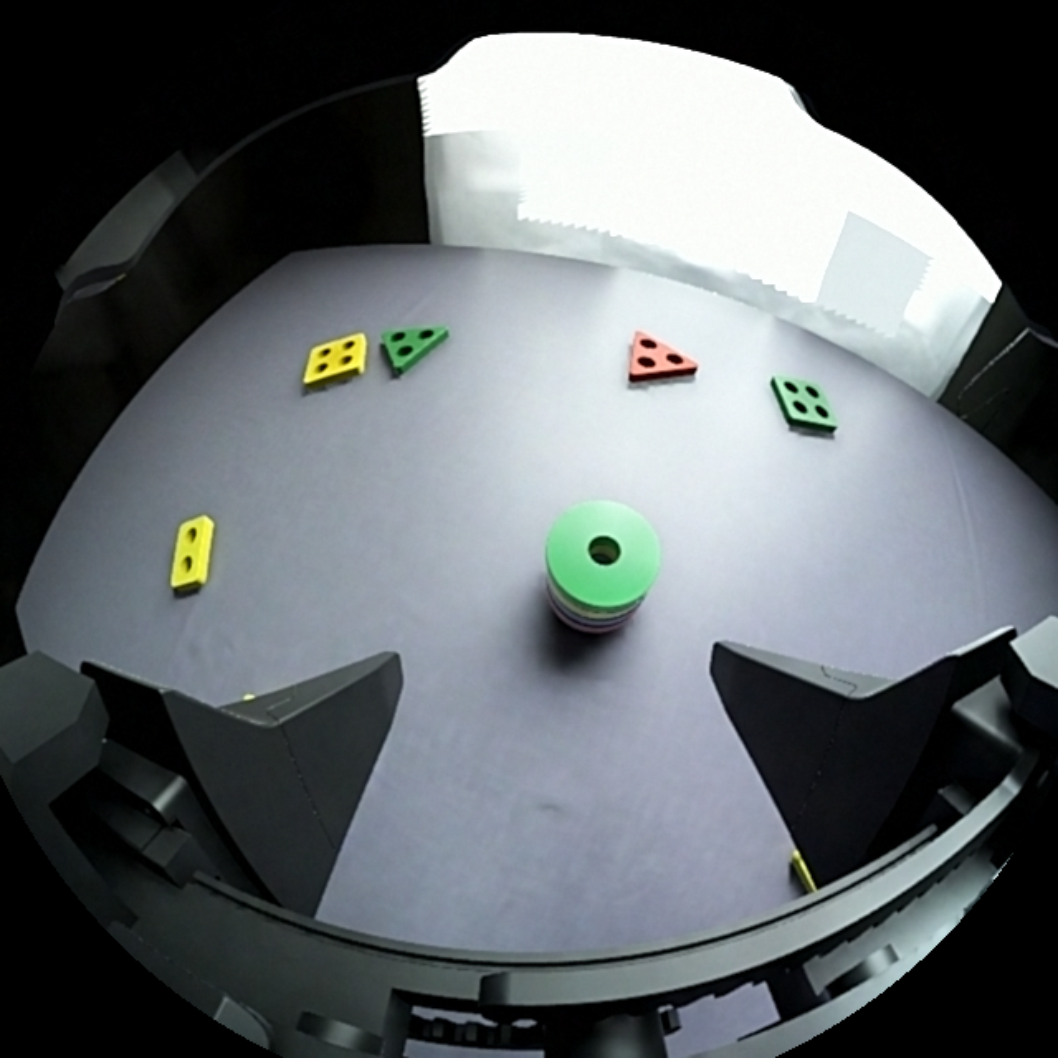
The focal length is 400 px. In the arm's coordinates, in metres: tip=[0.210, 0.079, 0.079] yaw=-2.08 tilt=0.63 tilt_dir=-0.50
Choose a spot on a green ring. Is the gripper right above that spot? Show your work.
Green ring: at (592, 579)
Going straight down, the gripper lands at: (552, 690)
Offset right in the image ≈ 0.015 m
Offset up in the image ≈ 0.037 m
Image right, in the arm's axes = (cos(yaw), sin(yaw)) = (cos(-2.08), sin(-2.08)) = (-0.487, -0.873)
Image up, in the arm's axes = (-sin(yaw), cos(yaw)) = (0.873, -0.487)
Move = offset right × image right + offset up × image up = 0.015 × (-0.487, -0.873) + 0.037 × (0.873, -0.487) = (0.025, -0.031) m
Target = tip + move = (0.210, 0.079) + (0.025, -0.031) = (0.235, 0.048) m
Length of the move = √(0.025² + (-0.031)²) = 0.040 m
Lined up (within 0.02 m)? 0.040 ≥ 0.02, so no
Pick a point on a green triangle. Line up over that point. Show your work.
Green triangle: at (399, 346)
Going straight down, the gripper lands at: (552, 690)
Offset right in the image ≈ -0.098 m
Offset up in the image ≈ 0.221 m
Image right, in the arm's axes = (cos(yaw), sin(yaw)) = (cos(-2.08), sin(-2.08)) = (-0.487, -0.873)
Image up, in the arm's axes = (-sin(yaw), cos(yaw)) = (0.873, -0.487)
Move = offset right × image right + offset up × image up = -0.098 × (-0.487, -0.873) + 0.221 × (0.873, -0.487) = (0.241, -0.022) m
Target = tip + move = (0.210, 0.079) + (0.241, -0.022) = (0.451, 0.057) m
Length of the move = √(0.241² + (-0.022)²) = 0.242 m
Lined up before the move (within 0.02 m)? 0.242 ≥ 0.02, so no
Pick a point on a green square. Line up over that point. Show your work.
Green square: at (810, 415)
Going straight down, the gripper lands at: (552, 690)
Offset right in the image ≈ 0.184 m
Offset up in the image ≈ 0.153 m
Image right, in the arm's axes = (cos(yaw), sin(yaw)) = (cos(-2.08), sin(-2.08)) = (-0.487, -0.873)
Image up, in the arm's axes = (-sin(yaw), cos(yaw)) = (0.873, -0.487)
Move = offset right × image right + offset up × image up = 0.184 × (-0.487, -0.873) + 0.153 × (0.873, -0.487) = (0.044, -0.235) m
Target = tip + move = (0.210, 0.079) + (0.044, -0.235) = (0.254, -0.156) m
Length of the move = √(0.044² + (-0.235)²) = 0.239 m
Lined up before the move (within 0.02 m)? 0.239 ≥ 0.02, so no
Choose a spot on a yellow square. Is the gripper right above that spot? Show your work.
Yellow square: at (324, 361)
Going straight down, the gripper lands at: (552, 690)
Offset right in the image ≈ -0.159 m
Offset up in the image ≈ 0.217 m
Image right, in the arm's axes = (cos(yaw), sin(yaw)) = (cos(-2.08), sin(-2.08)) = (-0.487, -0.873)
Image up, in the arm's axes = (-sin(yaw), cos(yaw)) = (0.873, -0.487)
Move = offset right × image right + offset up × image up = -0.159 × (-0.487, -0.873) + 0.217 × (0.873, -0.487) = (0.267, 0.033) m
Target = tip + move = (0.210, 0.079) + (0.267, 0.033) = (0.477, 0.112) m
Length of the move = √(0.267² + 0.033²) = 0.269 m
Lined up (within 0.02 m)? 0.269 ≥ 0.02, so no
